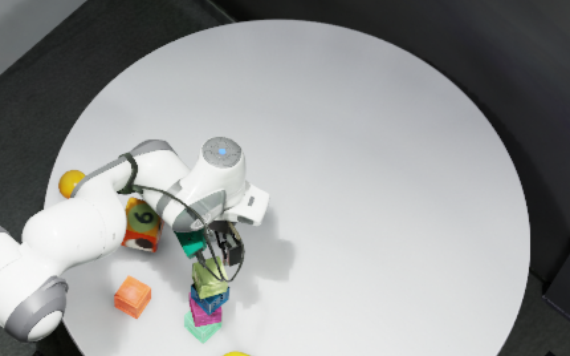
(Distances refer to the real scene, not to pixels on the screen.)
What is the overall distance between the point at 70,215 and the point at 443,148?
1195 mm

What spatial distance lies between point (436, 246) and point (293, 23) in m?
0.608

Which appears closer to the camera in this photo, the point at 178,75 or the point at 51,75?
the point at 178,75

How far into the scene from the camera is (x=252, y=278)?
4.004m

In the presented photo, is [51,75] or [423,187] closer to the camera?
[423,187]

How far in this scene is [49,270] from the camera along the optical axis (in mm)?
3180

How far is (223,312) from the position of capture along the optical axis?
3964 mm

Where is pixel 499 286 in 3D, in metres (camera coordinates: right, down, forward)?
(0.437, 0.221, 4.026)

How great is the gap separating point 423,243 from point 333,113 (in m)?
0.353

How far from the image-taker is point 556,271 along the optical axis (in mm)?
4753

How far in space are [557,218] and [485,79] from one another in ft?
1.341

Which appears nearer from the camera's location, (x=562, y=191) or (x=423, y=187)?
(x=423, y=187)

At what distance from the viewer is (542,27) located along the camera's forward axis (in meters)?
4.082

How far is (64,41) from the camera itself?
5.092 metres

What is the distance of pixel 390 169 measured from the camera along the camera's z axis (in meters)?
4.140

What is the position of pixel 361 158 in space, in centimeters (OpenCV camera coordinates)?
(16.0, -4.0, 414.8)

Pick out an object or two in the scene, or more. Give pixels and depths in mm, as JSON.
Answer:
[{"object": "orange block", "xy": [133, 290], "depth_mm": 3921}]

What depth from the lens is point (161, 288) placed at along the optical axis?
156.74 inches
